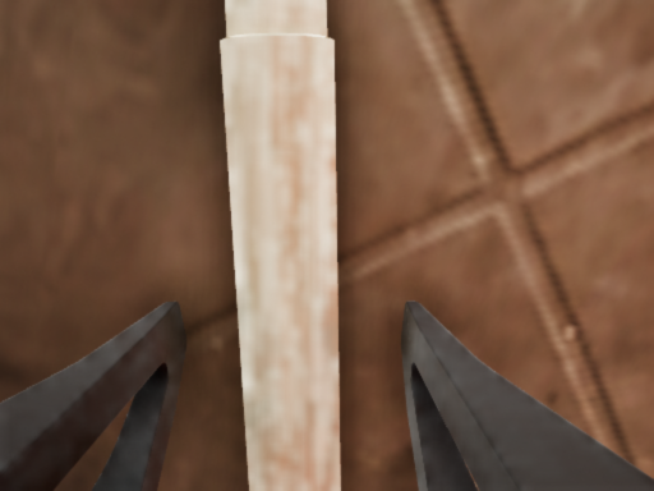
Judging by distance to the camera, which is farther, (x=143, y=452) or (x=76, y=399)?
(x=143, y=452)

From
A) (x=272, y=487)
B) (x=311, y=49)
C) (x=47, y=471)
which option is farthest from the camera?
(x=272, y=487)

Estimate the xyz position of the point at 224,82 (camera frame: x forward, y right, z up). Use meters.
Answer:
(0.093, -0.020, 0.031)

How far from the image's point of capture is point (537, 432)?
64 mm

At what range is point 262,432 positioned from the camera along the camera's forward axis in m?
0.11

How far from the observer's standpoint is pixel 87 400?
75 millimetres

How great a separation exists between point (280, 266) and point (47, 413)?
46mm

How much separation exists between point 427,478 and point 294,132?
7.3 centimetres

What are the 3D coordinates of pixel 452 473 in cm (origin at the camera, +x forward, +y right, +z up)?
(9.8, 2.5, -4.6)

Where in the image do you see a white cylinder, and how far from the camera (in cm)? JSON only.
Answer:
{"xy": [299, 164], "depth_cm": 9.2}

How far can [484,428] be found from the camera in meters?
0.07

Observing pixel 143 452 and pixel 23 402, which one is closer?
pixel 23 402

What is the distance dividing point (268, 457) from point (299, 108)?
7.8 centimetres

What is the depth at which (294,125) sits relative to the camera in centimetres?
9.0

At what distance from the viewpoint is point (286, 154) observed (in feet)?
0.30

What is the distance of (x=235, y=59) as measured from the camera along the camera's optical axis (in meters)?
0.09

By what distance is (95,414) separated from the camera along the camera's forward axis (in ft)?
0.26

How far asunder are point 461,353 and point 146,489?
0.226ft
